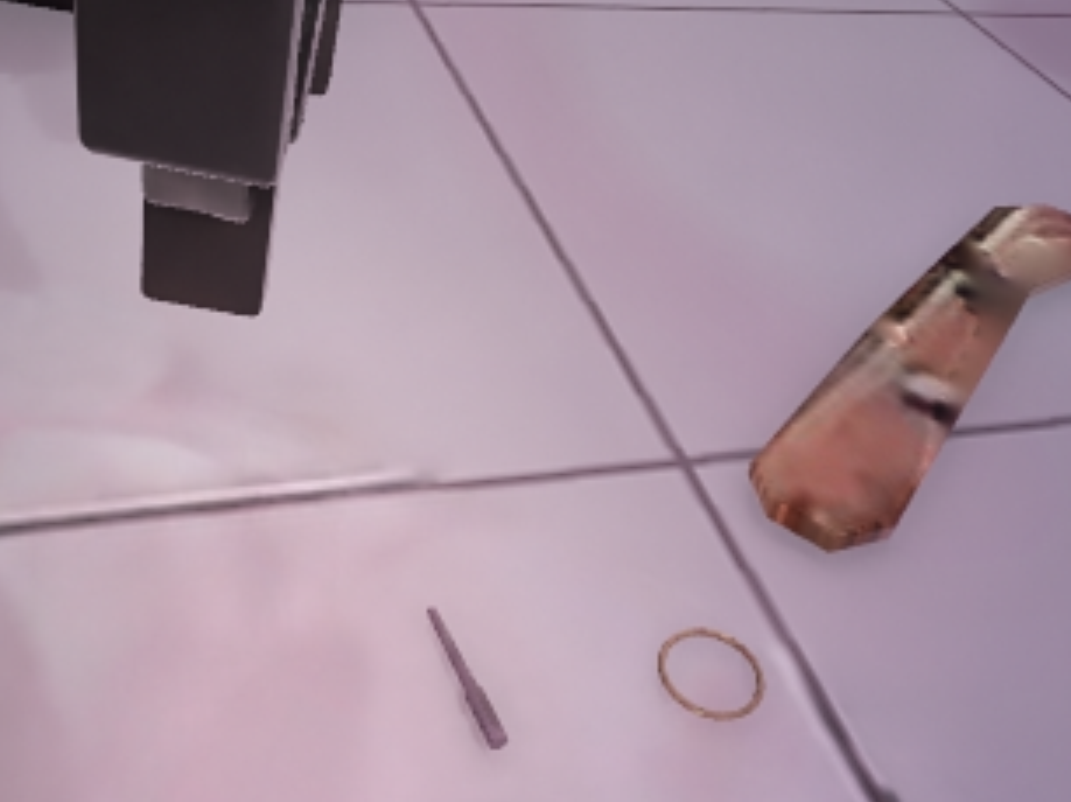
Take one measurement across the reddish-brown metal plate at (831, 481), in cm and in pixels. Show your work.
Actual span ≈ 4.0 cm
Edge pixels: (872, 322), (969, 400)
Span in the image = √((969 − 872)² + (400 − 322)²) = 124 px
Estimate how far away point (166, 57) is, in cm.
15.7
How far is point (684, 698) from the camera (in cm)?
28.6
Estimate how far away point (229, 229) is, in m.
0.208
